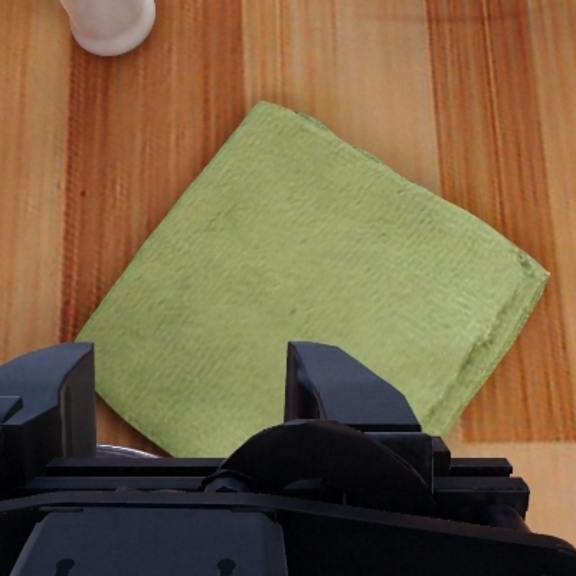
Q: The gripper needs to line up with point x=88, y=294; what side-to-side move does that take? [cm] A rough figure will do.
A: 4 cm to the left
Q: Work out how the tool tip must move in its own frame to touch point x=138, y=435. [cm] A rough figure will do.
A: 2 cm to the left, 4 cm down, 7 cm forward
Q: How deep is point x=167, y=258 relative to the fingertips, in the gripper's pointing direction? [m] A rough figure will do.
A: 0.08 m
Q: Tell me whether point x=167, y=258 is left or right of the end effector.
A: Left
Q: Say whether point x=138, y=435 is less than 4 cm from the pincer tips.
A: No
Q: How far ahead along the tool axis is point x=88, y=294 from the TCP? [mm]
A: 92 mm
